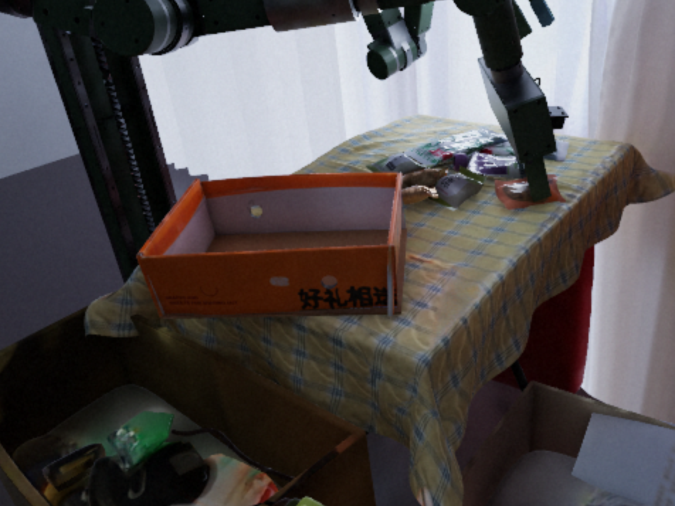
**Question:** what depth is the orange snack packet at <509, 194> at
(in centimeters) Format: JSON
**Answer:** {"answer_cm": 77.7}

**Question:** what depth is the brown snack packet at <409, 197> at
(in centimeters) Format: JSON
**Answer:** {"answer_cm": 80.5}

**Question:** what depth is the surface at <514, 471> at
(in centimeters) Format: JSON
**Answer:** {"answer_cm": 65.9}

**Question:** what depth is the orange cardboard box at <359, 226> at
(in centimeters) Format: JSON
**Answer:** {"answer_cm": 76.0}

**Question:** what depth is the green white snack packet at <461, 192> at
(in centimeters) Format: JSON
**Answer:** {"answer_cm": 80.6}

